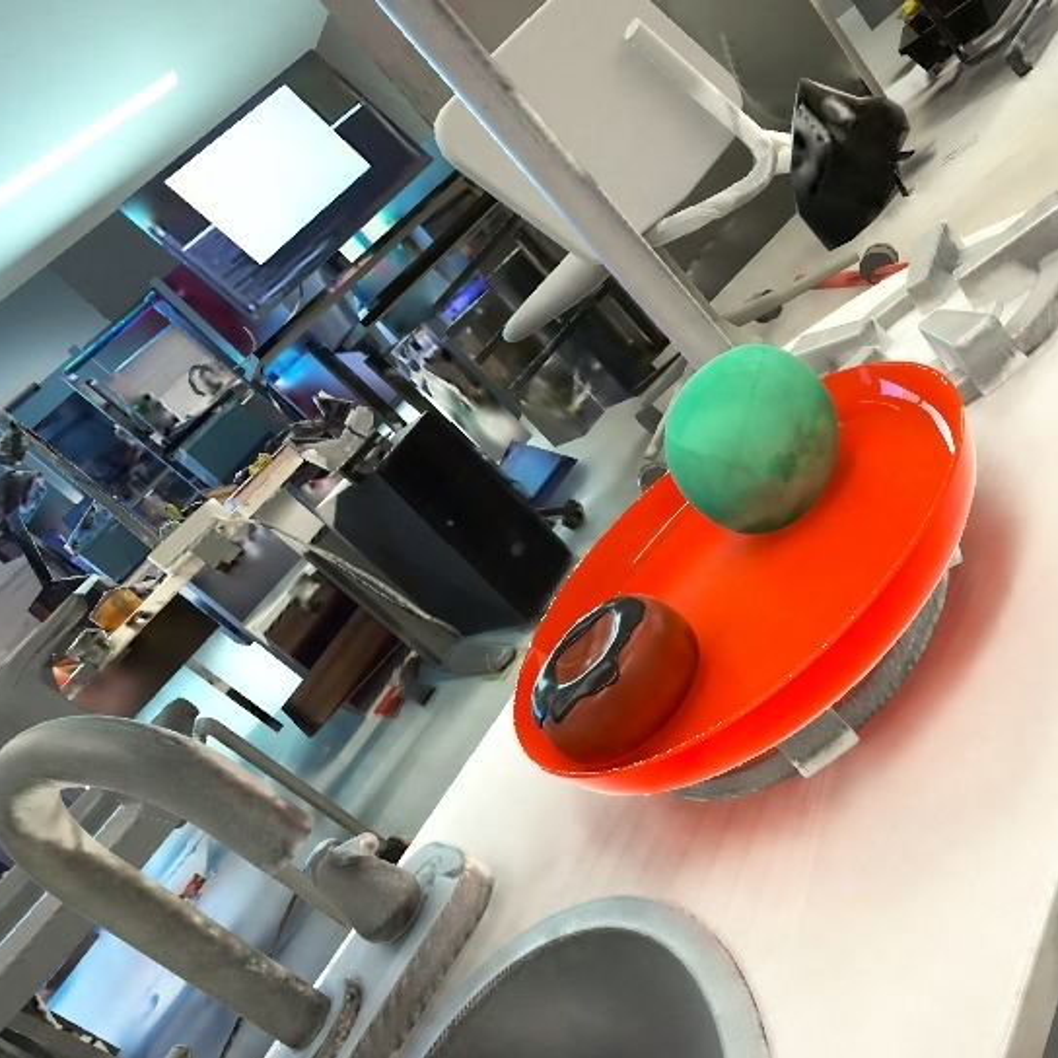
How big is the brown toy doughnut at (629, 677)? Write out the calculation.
Physical size ≈ 5.8 cm
Edge pixels: (550, 744), (680, 614)
Size in the image = sqrt((680 - 550)^2 + (744 - 614)^2) = 184 px
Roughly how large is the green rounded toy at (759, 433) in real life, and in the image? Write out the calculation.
Physical size ≈ 6.1 cm
Edge pixels: (690, 503), (818, 375)
Size in the image = sqrt((818 - 690)^2 + (503 - 375)^2) = 181 px
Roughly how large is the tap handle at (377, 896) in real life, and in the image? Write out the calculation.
Physical size ≈ 4.5 cm
Edge pixels: (324, 840), (407, 927)
Size in the image = sqrt((407 - 324)^2 + (927 - 840)^2) = 120 px
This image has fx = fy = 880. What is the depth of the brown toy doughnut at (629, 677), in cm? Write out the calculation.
Distance from the camera = focal length * physical size / size in the image = 880 * 5.8 / 184 = 27.7 cm
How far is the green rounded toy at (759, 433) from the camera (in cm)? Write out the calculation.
Distance from the camera = focal length * physical size / size in the image = 880 * 6.1 / 181 = 29.7 cm
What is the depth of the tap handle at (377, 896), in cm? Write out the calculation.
Distance from the camera = focal length * physical size / size in the image = 880 * 4.5 / 120 = 33.0 cm
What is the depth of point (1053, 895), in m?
0.179
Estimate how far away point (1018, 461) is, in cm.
28.9
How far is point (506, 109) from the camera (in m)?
0.443
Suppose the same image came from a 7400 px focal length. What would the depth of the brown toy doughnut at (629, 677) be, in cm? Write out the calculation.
Distance from the camera = focal length * physical size / size in the image = 7400 * 5.8 / 184 = 233.3 cm
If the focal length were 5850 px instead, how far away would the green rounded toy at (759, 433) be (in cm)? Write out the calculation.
Distance from the camera = focal length * physical size / size in the image = 5850 * 6.1 / 181 = 197.2 cm
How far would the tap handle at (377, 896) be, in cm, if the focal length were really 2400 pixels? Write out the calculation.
Distance from the camera = focal length * physical size / size in the image = 2400 * 4.5 / 120 = 90.0 cm
